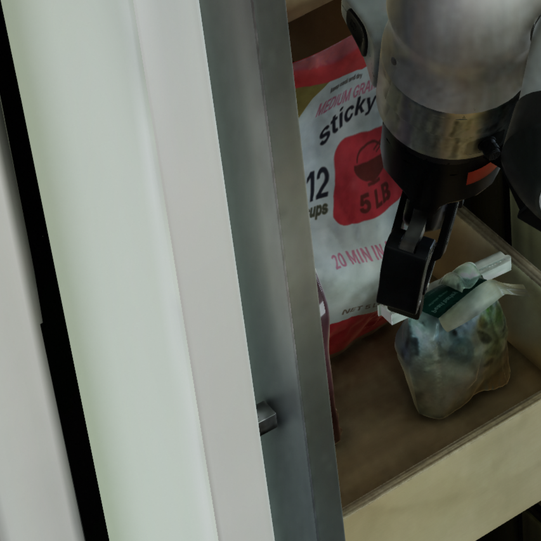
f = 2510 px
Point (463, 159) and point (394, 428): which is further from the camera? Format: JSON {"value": "point (394, 428)"}
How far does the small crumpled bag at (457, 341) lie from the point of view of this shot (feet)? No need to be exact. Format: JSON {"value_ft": 6}
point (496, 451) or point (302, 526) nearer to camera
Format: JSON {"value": "point (302, 526)"}
